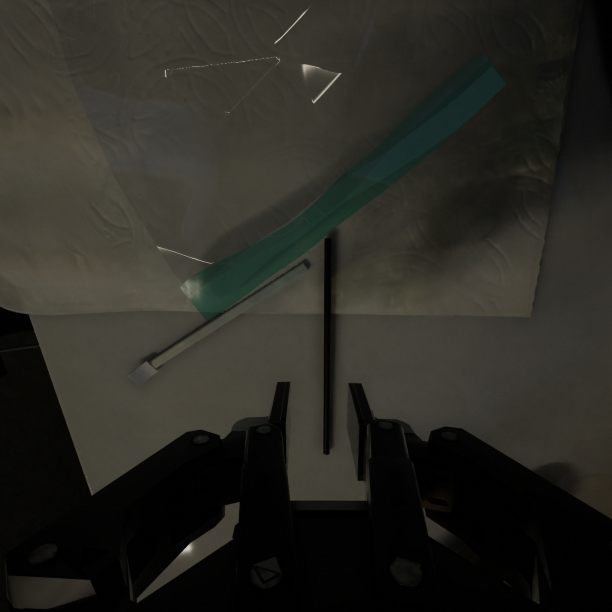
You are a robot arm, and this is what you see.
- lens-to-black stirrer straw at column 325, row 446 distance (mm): 223
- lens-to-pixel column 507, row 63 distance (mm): 183
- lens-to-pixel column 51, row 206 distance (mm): 200
